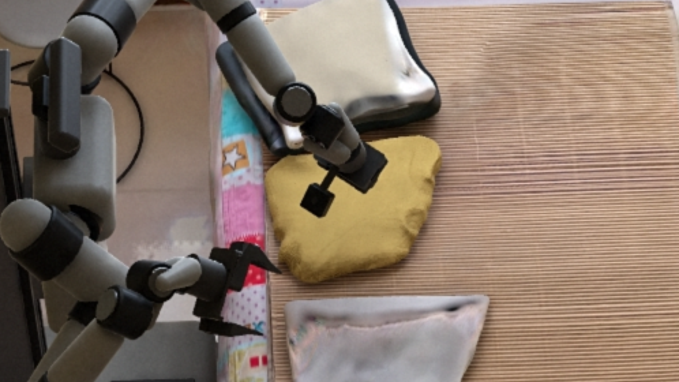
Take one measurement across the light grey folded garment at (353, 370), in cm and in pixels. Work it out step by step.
Physical size ≈ 27.9 cm
Edge pixels: (292, 372), (466, 369)
Size in the image = sqrt((466 - 292)^2 + (372 - 369)^2) = 174 px
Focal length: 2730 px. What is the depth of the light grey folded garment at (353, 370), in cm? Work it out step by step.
Distance = focal length * physical size / size in the image = 2730 * 27.9 / 174 = 437.7 cm
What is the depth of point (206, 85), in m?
5.34
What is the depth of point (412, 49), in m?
4.64
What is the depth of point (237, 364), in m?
4.41
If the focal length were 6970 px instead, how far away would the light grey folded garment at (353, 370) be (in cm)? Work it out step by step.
Distance = focal length * physical size / size in the image = 6970 * 27.9 / 174 = 1117.6 cm
